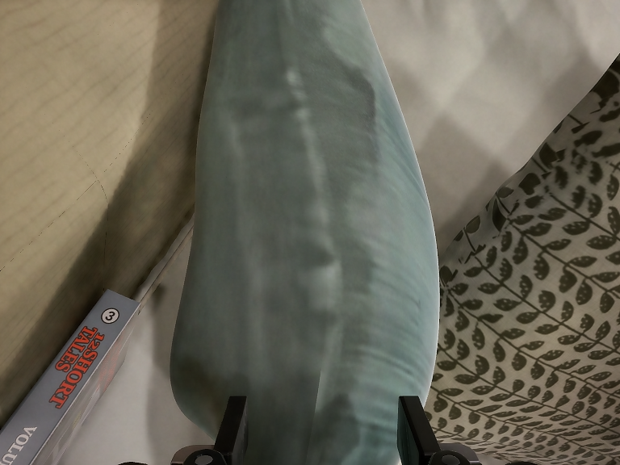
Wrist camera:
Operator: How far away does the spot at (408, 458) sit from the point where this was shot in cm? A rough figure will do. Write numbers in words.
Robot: Seventeen centimetres.
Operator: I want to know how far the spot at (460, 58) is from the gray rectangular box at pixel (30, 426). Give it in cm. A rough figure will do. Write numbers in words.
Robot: Forty-nine centimetres.
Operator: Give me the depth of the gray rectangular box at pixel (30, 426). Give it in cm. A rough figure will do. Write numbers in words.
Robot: Twenty-nine centimetres.
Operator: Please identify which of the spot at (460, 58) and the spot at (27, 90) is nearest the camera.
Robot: The spot at (27, 90).
